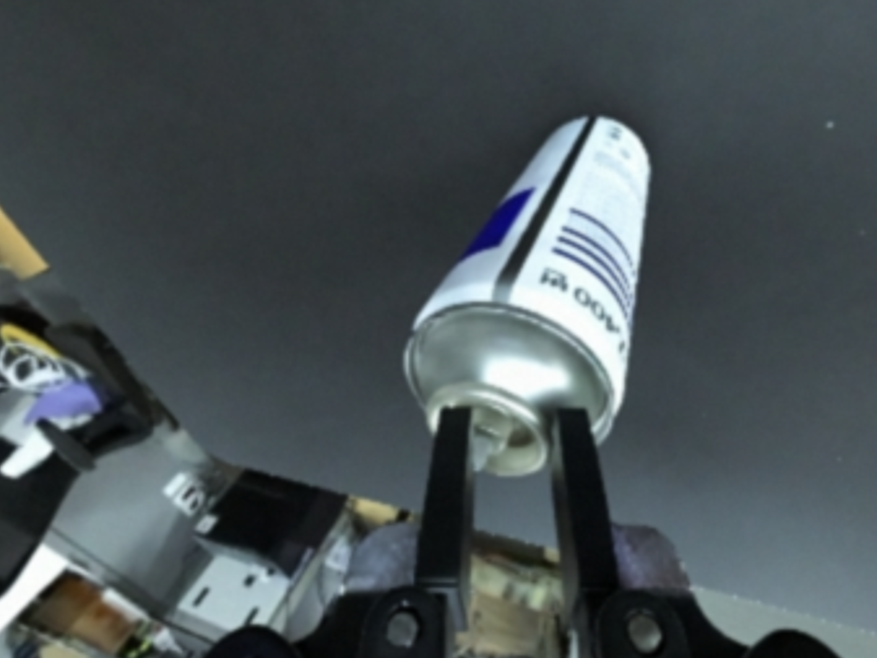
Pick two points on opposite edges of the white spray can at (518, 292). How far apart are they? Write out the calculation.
Physical span ≈ 5.4 cm
Edge pixels: (442, 283), (632, 306)
Apparent span = √((632 − 442)² + (306 − 283)²) = 191 px
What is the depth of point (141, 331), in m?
0.505
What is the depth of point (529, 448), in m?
0.110
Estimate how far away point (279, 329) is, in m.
0.418
